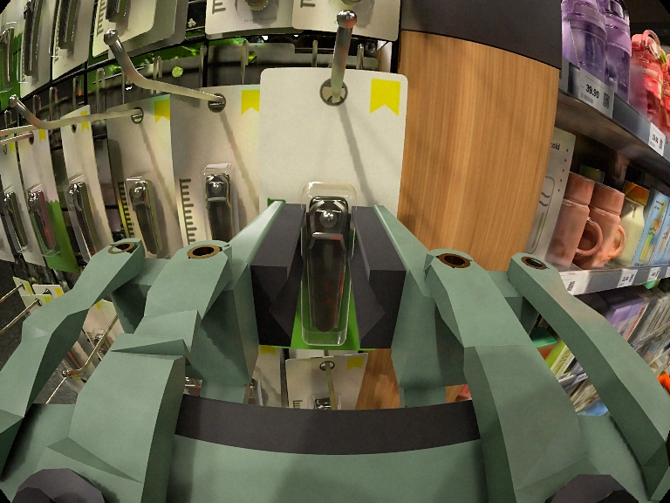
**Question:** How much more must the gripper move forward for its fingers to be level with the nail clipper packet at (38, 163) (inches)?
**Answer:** Approximately 1.6 inches.

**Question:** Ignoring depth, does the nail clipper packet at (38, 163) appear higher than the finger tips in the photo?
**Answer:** Yes.

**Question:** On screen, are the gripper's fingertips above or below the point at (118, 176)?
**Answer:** Below.

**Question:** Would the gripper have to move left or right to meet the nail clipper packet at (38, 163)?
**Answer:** Left.

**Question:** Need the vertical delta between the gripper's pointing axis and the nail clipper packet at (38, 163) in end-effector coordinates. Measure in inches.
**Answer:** Up 1.9 inches.

